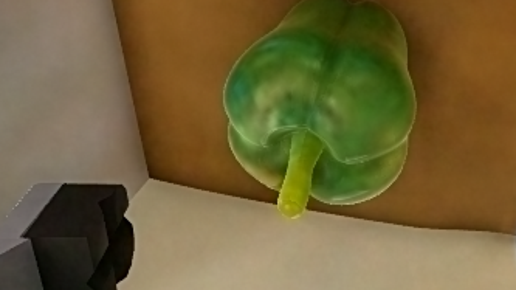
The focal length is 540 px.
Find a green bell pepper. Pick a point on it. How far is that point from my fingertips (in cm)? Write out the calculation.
Where the fingertips would meet: at (325, 211), depth ≈ 10.0 cm
Green bell pepper: at (302, 100), depth ≈ 12.1 cm
Forward = object depth - fingertip depth = 12.1 - 10.0 = 2.1 cm
Right of the fingertips ≈ -0.4 cm
Down from the fingertips ≈ -2.0 cm
Total distance = sqrt(forward^2 + right^2 + down^2) = sqrt(2.1^2 + (-0.4)^2 + (-2.0)^2) = 2.9 cm
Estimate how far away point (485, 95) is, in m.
0.164
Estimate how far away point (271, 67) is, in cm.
12.2
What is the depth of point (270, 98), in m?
0.122
